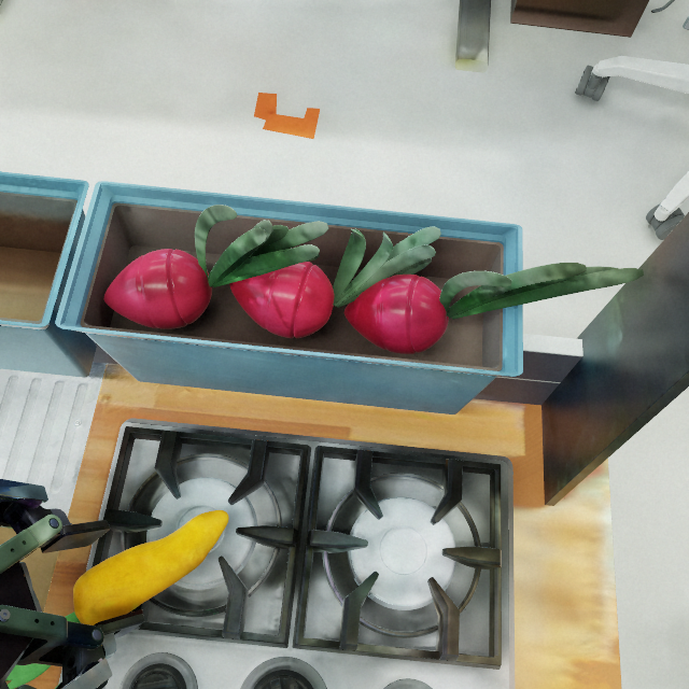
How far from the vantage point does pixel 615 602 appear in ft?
1.628

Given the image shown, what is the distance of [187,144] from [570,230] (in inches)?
29.99

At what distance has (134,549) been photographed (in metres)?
0.443

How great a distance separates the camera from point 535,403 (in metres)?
0.555

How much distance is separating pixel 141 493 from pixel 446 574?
221 mm

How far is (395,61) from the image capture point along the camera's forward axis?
1501 millimetres

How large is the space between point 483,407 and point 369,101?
105.4 cm

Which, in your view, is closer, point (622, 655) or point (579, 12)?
point (622, 655)

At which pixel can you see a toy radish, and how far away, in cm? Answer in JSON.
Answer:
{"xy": [393, 304], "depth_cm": 40.5}

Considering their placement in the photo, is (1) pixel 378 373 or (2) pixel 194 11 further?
(2) pixel 194 11

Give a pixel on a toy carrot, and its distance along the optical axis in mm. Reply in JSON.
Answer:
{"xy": [106, 598], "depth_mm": 421}

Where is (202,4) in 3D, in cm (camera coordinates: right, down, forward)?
(-31.4, -75.4, 155.4)

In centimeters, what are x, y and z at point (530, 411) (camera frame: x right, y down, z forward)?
(14.7, 5.3, 55.5)

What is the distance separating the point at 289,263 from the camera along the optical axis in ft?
1.257

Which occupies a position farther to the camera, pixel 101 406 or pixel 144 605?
pixel 101 406

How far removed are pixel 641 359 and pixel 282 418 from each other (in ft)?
0.889

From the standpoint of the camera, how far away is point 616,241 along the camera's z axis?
4.340 ft

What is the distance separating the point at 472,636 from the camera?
0.469 meters

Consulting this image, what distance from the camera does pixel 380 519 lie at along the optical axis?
492 mm
